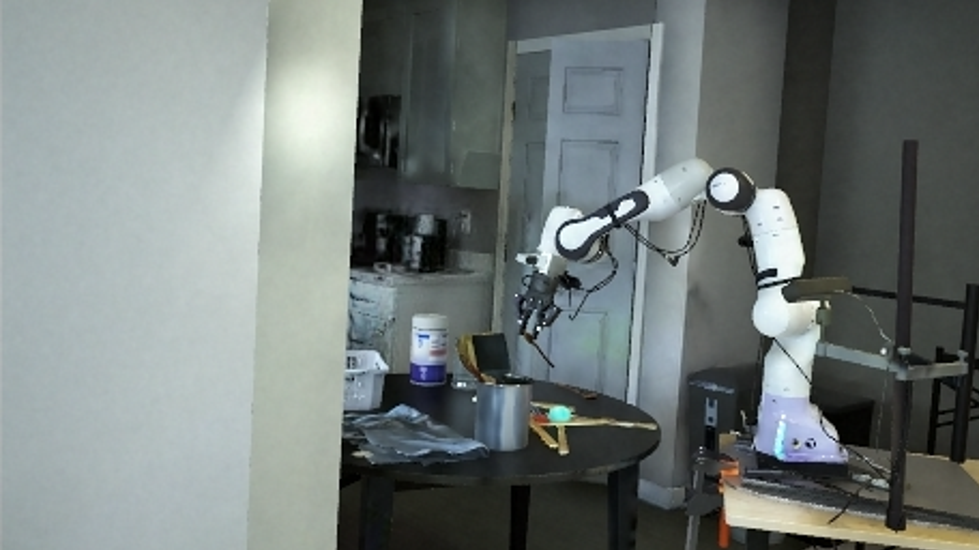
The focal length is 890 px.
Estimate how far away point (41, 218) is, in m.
1.031
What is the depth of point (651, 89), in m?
3.972
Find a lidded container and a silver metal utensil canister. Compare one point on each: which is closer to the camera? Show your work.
Lidded container: pixel (428, 374), depth ≈ 270.9 cm
Silver metal utensil canister: pixel (505, 402), depth ≈ 208.0 cm
Comparison: 208.0 < 270.9
Closer to the camera: silver metal utensil canister
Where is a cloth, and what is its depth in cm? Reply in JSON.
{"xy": [368, 432], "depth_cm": 207.5}
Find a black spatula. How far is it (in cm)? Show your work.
Position in the image: (494, 359)
Edges: (488, 335), (495, 377)
Size in pixels = √((495 − 488)² + (377 − 335)²) = 43 px
Physical size ≈ 10.0 cm
Distance from the camera = focal length × physical size / size in pixels = 890 × 10.0 / 43 = 207.0 cm
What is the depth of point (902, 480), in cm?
180.9
